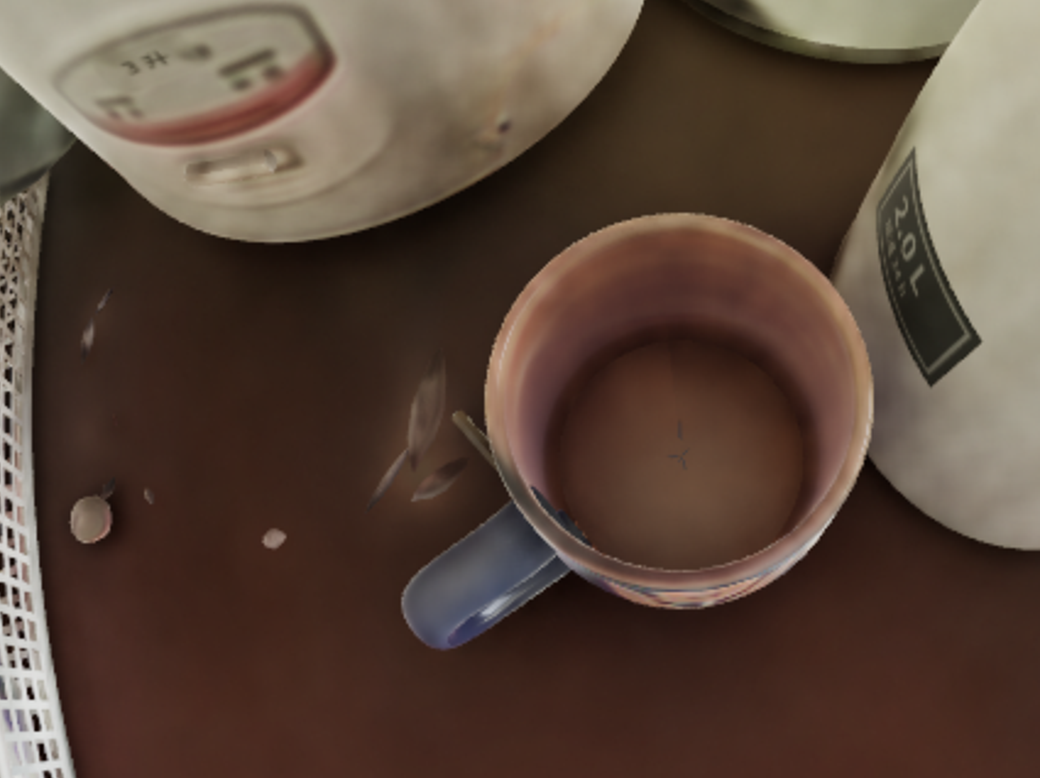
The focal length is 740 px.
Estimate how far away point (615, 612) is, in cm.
23.0
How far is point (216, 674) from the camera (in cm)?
23.0
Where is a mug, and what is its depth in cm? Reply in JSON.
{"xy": [652, 368], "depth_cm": 24.5}
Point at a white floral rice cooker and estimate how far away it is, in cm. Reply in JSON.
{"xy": [250, 6], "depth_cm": 14.2}
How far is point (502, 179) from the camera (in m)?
0.276
